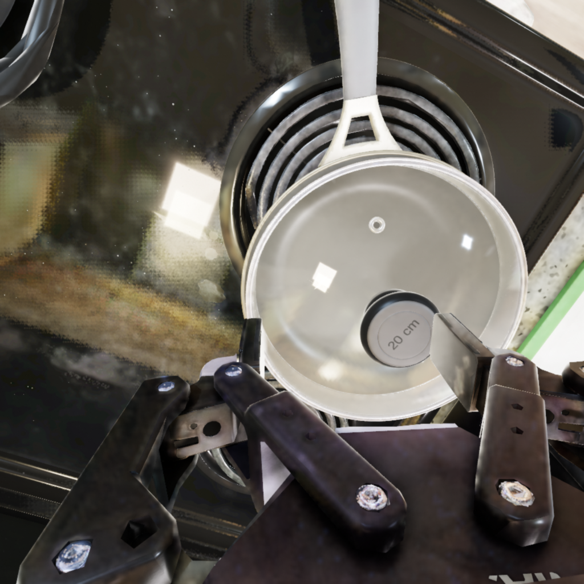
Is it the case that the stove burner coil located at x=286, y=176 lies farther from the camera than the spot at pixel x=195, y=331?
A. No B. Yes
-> A. No
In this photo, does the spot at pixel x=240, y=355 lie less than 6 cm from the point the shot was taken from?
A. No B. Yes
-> A. No
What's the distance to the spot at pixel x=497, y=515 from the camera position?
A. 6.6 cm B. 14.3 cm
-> A. 6.6 cm
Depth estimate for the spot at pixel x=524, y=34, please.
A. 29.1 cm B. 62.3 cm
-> A. 29.1 cm
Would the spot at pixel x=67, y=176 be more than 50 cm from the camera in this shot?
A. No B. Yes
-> A. No
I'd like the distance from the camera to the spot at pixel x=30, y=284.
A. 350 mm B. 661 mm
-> A. 350 mm
